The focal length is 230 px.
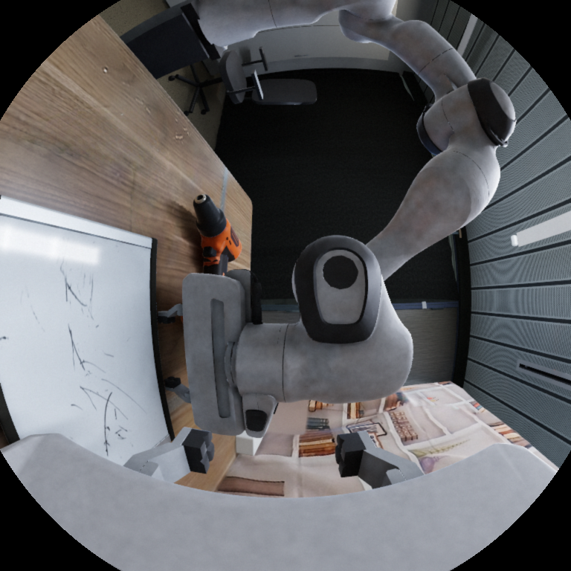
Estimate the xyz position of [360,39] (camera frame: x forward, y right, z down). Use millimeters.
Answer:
(271, 168, -555)

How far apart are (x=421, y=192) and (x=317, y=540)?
1.111 feet

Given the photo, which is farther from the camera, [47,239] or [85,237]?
[85,237]

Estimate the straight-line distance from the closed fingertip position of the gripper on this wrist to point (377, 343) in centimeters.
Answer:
13.7

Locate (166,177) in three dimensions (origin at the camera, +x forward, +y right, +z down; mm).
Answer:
(269, -169, -154)

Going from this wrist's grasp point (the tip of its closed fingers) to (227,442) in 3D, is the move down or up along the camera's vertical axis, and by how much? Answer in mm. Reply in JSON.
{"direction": "down", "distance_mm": 293}

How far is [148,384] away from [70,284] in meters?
0.151

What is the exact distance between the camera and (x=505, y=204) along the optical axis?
39.41 inches

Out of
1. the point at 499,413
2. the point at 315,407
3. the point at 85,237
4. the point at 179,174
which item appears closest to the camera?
the point at 85,237

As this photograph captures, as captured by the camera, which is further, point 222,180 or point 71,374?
point 222,180

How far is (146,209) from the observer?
0.237m

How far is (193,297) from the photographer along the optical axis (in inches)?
9.35

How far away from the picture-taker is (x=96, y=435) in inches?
5.03

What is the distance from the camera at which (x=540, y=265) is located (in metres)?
0.736

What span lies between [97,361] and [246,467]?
489 millimetres

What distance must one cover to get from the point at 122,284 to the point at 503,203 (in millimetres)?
2027

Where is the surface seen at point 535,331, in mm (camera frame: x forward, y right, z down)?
(764, 1551, 288)

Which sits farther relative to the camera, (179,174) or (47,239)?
(179,174)

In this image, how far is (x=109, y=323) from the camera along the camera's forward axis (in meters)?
0.176

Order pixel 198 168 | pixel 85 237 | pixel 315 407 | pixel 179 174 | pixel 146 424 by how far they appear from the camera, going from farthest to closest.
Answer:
pixel 315 407, pixel 198 168, pixel 179 174, pixel 146 424, pixel 85 237

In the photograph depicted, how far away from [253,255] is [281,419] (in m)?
1.412

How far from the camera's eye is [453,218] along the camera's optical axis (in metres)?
0.232

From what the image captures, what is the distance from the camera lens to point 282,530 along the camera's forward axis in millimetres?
33

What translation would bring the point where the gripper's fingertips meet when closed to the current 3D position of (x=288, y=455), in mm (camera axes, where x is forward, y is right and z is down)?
(403, 13, 382)

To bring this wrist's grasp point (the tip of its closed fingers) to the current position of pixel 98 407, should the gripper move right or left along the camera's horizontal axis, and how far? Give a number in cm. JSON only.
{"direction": "left", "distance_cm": 17.2}

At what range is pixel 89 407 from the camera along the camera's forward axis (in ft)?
0.430

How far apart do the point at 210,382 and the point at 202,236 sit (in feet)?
0.752
